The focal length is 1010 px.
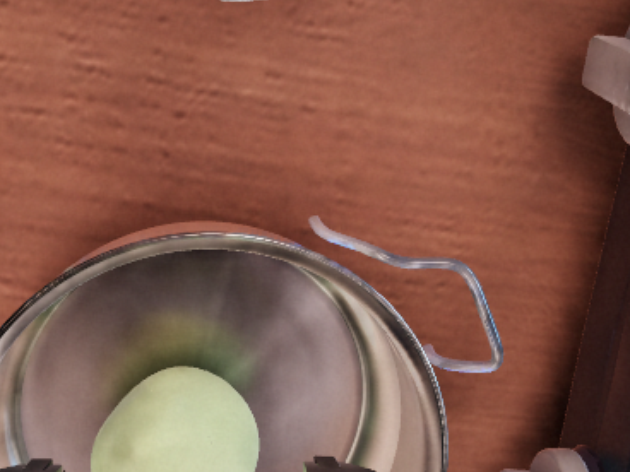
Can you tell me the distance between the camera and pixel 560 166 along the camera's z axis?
21.7 centimetres

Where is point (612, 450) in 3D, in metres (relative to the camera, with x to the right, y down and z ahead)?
(0.058, 0.042, 0.205)

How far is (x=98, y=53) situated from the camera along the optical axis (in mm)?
199

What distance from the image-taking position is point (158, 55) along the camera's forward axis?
200mm

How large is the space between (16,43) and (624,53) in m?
0.115

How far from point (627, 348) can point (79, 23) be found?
0.125 metres

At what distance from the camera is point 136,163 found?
206mm

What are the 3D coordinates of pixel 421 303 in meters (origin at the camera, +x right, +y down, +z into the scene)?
(0.023, 0.015, 0.222)

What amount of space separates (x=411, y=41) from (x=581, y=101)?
0.038m

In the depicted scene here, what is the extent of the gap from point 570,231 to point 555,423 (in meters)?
0.045

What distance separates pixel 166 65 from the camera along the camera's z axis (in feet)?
0.659

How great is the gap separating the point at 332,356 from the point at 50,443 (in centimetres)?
6.5

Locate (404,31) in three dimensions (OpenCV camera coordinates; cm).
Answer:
(1.8, -4.1, 20.5)

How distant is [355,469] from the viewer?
0.588ft

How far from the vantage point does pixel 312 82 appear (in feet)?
0.674

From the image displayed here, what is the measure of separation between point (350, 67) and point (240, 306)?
0.183 feet

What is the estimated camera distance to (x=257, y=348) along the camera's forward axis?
0.720 feet

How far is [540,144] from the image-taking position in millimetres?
215
